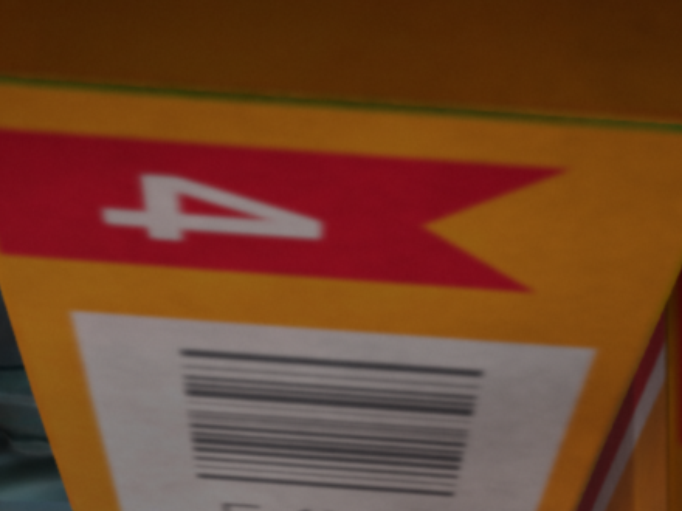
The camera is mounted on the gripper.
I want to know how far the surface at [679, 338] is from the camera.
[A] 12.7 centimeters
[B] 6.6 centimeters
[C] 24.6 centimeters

[A] 12.7 centimeters

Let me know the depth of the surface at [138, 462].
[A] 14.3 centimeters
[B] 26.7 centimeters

[A] 14.3 centimeters

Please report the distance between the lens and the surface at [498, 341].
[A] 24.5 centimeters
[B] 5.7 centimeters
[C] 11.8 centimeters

[C] 11.8 centimeters

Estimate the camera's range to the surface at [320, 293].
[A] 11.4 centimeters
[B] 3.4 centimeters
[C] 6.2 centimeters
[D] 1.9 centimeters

[A] 11.4 centimeters

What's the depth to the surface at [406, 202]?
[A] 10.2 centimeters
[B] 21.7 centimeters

[A] 10.2 centimeters

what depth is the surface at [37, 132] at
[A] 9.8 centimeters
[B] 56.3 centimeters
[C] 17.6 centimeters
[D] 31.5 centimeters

[A] 9.8 centimeters

